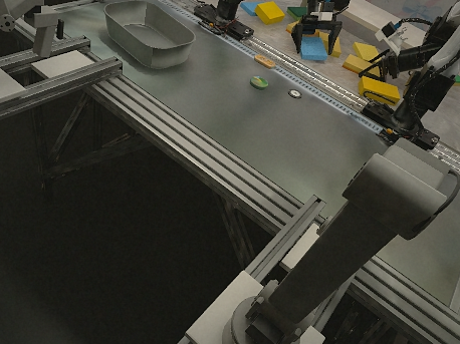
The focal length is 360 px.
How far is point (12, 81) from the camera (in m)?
0.68
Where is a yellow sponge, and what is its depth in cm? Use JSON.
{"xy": [265, 10], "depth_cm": 120.6}
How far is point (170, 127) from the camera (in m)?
0.78
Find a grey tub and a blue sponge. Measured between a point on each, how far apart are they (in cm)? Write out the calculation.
Grey tub: pixel (137, 30), depth ≈ 99.9 cm
Blue sponge: pixel (309, 49), depth ≈ 111.5 cm
Difference across the image ≈ 51.5 cm
Depth difference = 111.5 - 99.9 = 11.6 cm
Straight-line distance = sqrt(difference across the image^2 + depth difference^2) = sqrt(51.5^2 + 11.6^2) = 52.8 cm
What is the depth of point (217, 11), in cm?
110.4
